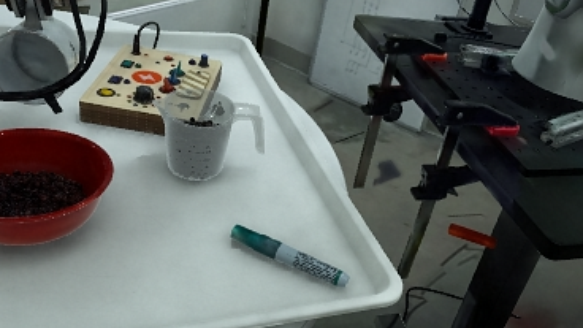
farther from camera: the surface at (x=377, y=0) than the measuring cup at pixel (x=182, y=148)? Return JSON.
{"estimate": true}
Give me the depth of the red bowl at pixel (x=76, y=152). [m] Return JSON.
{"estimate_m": 0.686}
i need the depth for the surface at (x=404, y=105)
[m] Return JSON.
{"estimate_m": 2.463}
Estimate the distance that separates the red bowl at pixel (x=76, y=152) and the surface at (x=176, y=286). [m] Return JSON.
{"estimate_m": 0.200}
From where this photo was taken, how far away is the surface at (x=53, y=57) in m? Return JSON.
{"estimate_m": 0.773}
